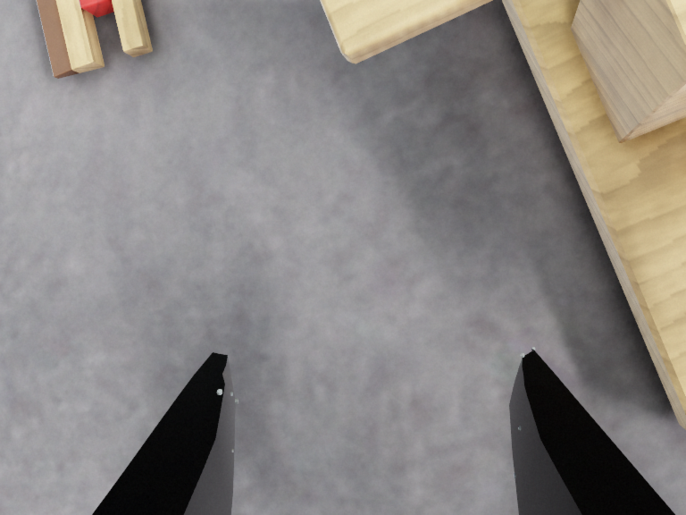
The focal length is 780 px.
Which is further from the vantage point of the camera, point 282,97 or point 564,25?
point 282,97

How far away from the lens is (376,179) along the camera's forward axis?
0.158 metres

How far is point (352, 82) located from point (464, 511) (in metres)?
0.089

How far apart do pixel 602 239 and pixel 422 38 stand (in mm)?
53

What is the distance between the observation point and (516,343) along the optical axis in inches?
5.99

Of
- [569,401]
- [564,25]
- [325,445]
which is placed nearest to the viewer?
[569,401]

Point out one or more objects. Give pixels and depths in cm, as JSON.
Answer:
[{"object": "shuttle", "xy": [79, 51], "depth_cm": 16.3}]

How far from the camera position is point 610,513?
80 millimetres

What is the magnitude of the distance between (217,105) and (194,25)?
0.70 inches

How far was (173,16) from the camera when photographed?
16.6 cm

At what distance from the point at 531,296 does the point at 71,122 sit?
0.343 feet

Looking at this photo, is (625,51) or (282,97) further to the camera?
(282,97)

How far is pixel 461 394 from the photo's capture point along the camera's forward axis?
15.4 cm

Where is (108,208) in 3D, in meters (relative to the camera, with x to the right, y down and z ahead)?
(-0.051, -0.011, 0.169)

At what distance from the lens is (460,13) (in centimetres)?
10.3

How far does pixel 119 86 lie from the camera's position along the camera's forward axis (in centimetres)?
16.8

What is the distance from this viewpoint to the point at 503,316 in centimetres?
15.3

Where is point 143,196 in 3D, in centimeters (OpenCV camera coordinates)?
(-4.3, -1.3, 16.7)
